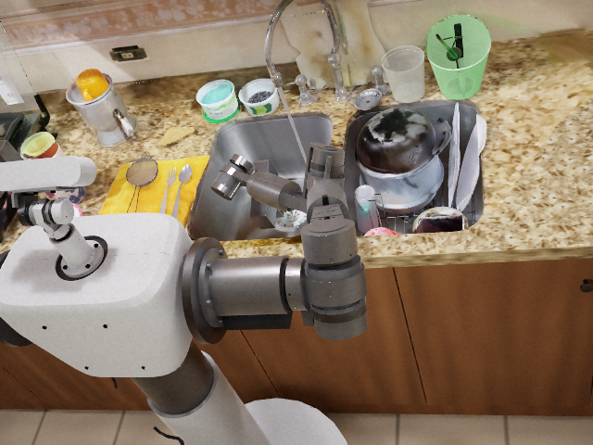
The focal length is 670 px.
[request] What's the range from the camera to the silver juicer at <117, 120>? I need it in meters. Just the number.
[reply] 1.96
[request] Judging from the image, how far is the cloudy plastic cup at <410, 88> from the chrome tap at <337, 71>? I need it in meters. Just the number.
[reply] 0.20
[request] Of the two, the spot at <448, 408> and the cloudy plastic cup at <410, 88>, which is closest to the camera?
[reply] cloudy plastic cup at <410, 88>
[request] Please tell me the depth of the small translucent cup at <364, 192> as seen from the camera. I need it in meters. Just the number.
[reply] 1.73
[request] Camera distance of the black upturned pot at <380, 143>? I need it in meters. Just the number.
[reply] 1.70
[request] What is the depth value of the chrome tap at <337, 71>? I need it in meters. Just the number.
[reply] 1.81
[request] 0.6 m: is the spot at <34, 199> farther than that from the camera? (Y/N)
[reply] Y
